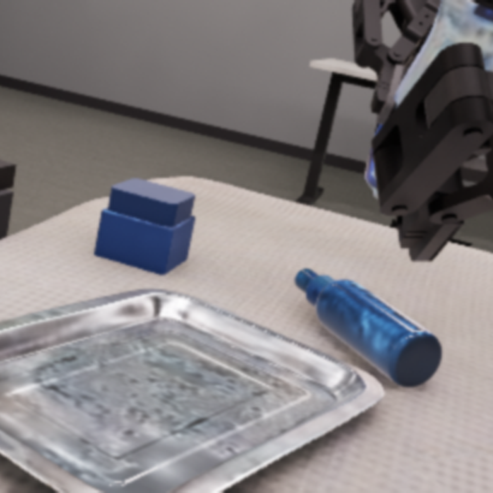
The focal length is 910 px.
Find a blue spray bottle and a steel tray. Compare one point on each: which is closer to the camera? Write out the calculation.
Blue spray bottle: pixel (396, 356), depth ≈ 58.5 cm
Steel tray: pixel (77, 421), depth ≈ 46.4 cm
Comparison: 46.4 < 58.5
Closer: steel tray
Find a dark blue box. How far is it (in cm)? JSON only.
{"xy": [146, 240], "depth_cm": 72.7}
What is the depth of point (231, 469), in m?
0.421
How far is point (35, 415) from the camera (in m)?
0.461
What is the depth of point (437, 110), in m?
0.248
